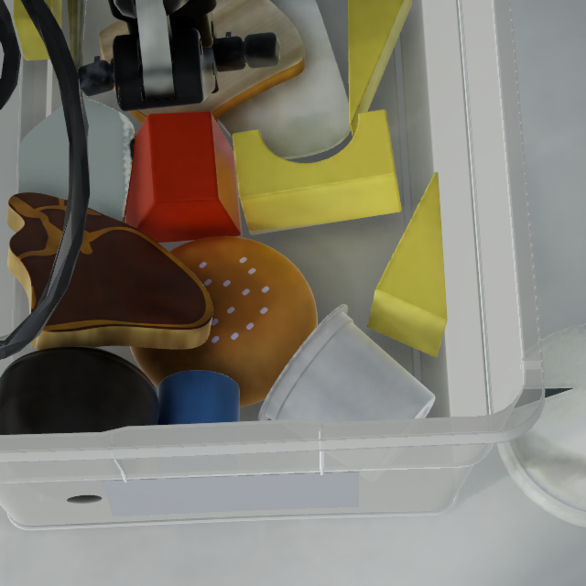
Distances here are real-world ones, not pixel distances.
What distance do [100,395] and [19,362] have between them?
32 mm

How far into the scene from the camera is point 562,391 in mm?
794

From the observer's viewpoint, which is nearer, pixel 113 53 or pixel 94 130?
pixel 113 53

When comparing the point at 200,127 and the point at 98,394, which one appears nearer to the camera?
the point at 98,394

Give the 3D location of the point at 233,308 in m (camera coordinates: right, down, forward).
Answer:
(-0.021, 0.005, 0.792)

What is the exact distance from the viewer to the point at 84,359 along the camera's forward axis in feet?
2.449

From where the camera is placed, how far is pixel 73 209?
0.542 meters

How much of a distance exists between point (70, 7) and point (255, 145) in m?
0.101

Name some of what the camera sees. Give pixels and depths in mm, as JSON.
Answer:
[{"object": "yellow arch block", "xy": [339, 199], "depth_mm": 812}, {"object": "yellow wedge block", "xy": [412, 287], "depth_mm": 772}, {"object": "black segmented strip", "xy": [242, 53], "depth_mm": 792}]

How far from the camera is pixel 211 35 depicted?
2.470 ft

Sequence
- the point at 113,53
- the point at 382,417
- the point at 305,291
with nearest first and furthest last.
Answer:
the point at 113,53
the point at 382,417
the point at 305,291

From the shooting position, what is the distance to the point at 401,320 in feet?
2.556

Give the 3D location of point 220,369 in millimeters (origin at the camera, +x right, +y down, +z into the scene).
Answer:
(-26, 27, 783)

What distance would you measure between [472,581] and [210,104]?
20.8cm

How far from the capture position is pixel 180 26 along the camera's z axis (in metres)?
0.752

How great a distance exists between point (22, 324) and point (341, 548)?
244 mm

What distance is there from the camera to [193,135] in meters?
0.814

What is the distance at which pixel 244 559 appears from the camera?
770mm
